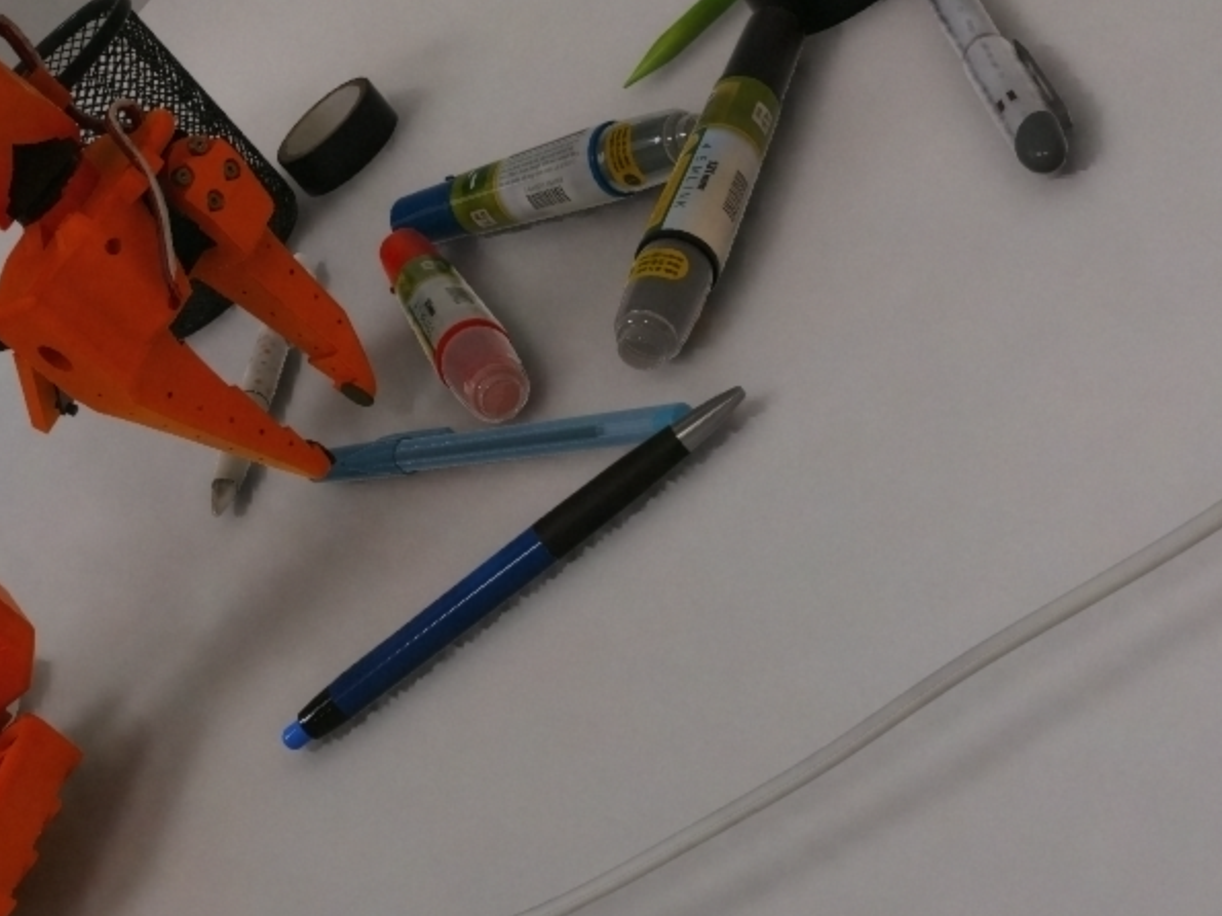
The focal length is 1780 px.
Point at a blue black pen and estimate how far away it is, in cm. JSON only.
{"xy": [461, 615], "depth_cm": 41.6}
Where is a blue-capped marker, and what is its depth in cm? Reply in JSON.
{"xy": [578, 175], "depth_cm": 51.1}
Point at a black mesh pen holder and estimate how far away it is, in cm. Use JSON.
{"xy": [118, 17], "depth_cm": 63.6}
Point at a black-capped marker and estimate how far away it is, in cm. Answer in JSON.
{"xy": [664, 276], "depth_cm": 43.3}
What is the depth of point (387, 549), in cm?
47.5
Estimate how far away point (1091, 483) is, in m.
0.32
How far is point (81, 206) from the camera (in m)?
0.44
